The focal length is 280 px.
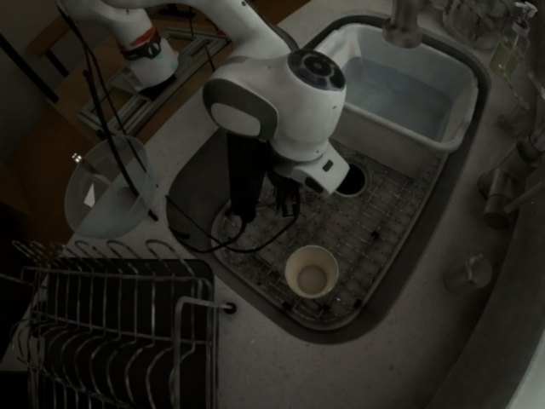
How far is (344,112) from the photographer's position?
54.2 cm

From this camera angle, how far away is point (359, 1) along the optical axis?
598 mm

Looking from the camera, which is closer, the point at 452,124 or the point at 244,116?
the point at 244,116

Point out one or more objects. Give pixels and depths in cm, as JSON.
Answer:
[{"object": "tap faucet", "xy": [530, 154], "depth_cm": 24.0}, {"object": "sink grid", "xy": [375, 236], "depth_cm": 57.7}, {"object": "tap spout", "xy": [404, 20], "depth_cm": 24.8}, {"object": "dish drying rack", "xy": [119, 328], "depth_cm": 27.5}, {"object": "soap dispenser cap", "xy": [520, 23], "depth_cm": 30.8}]

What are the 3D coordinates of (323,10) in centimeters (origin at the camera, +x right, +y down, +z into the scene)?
(12.9, -49.4, 59.2)

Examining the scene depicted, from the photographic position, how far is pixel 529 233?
10.87 inches

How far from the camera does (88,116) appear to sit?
31.28 inches

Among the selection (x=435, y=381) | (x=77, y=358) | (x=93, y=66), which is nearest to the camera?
(x=435, y=381)

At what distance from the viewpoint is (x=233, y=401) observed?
0.304m

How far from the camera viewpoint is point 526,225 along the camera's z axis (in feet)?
0.963

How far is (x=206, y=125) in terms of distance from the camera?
0.485m

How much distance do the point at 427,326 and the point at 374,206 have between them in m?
0.336

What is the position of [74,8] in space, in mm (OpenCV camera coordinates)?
(-468, -462, 433)

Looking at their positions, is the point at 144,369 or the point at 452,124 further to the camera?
the point at 452,124

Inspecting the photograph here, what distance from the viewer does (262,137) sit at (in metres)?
0.346

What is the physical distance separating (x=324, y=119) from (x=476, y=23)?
1.704 feet

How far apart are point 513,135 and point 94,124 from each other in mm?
1109

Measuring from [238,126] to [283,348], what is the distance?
11.26 inches
